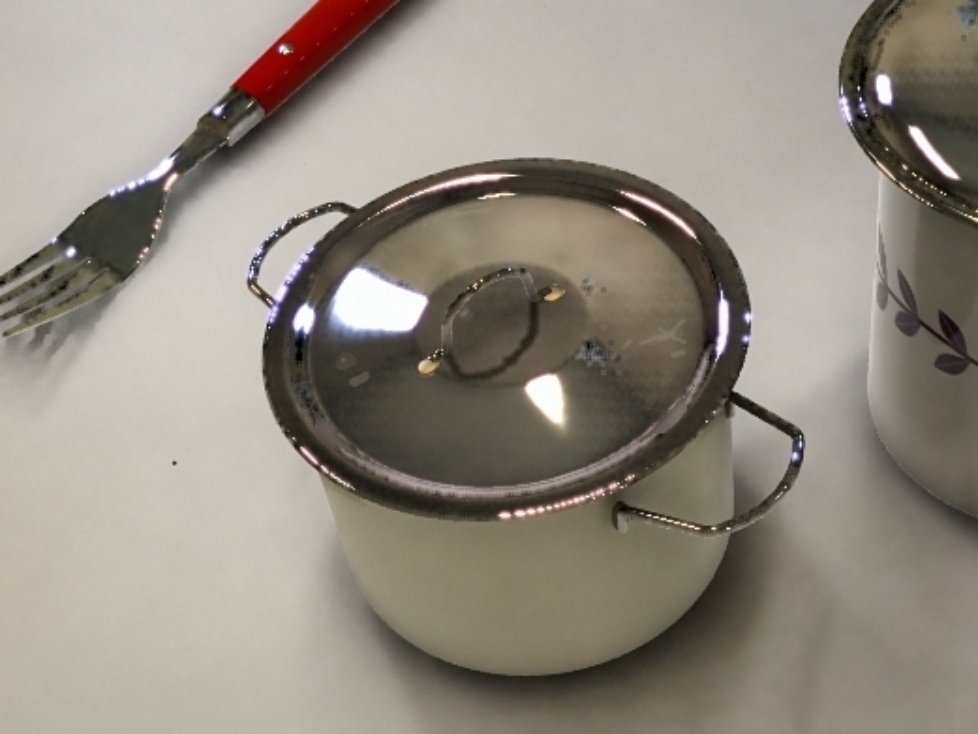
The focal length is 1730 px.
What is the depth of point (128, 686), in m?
0.391
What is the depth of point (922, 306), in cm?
35.1
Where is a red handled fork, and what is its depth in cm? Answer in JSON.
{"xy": [323, 34], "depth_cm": 51.5}
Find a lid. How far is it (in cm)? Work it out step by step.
Location: (382, 342)
Edge pixels: (267, 399), (744, 280)
Size in the image = sqrt((744 - 267)^2 + (399 - 280)^2) = 492 px
True size ≈ 9.9 cm
Depth = focal length * true size / size in the image = 1730 * 9.9 / 492 = 34.8 cm
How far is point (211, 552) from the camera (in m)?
0.411
